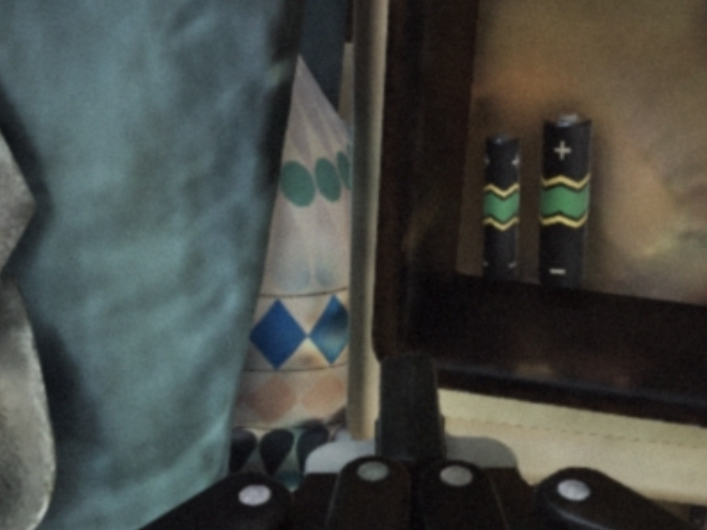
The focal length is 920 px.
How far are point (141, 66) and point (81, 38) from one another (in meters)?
0.015

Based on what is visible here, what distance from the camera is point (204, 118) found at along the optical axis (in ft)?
0.815

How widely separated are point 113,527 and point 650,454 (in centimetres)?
19.1

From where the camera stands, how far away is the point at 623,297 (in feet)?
0.884

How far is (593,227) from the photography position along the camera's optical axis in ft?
0.868

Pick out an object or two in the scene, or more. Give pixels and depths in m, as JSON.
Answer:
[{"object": "large battery", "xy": [557, 232], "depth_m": 0.254}, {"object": "small battery", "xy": [499, 268], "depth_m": 0.266}]

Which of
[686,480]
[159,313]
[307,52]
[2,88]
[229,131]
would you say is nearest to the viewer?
[2,88]

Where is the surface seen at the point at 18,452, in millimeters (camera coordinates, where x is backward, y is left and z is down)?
(-285, 103, 58)

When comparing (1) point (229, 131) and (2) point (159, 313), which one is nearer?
(1) point (229, 131)

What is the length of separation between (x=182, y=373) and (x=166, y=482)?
53 millimetres

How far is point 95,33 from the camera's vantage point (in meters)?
0.228

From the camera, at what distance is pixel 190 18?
23.2cm

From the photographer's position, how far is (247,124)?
25.9 centimetres

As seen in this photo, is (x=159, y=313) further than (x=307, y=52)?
No

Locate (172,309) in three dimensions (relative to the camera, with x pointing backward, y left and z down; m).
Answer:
(-0.282, 0.055, 0.014)

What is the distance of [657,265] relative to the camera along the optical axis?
0.264m

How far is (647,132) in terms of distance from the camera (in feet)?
0.823

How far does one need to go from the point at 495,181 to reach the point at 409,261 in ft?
0.118
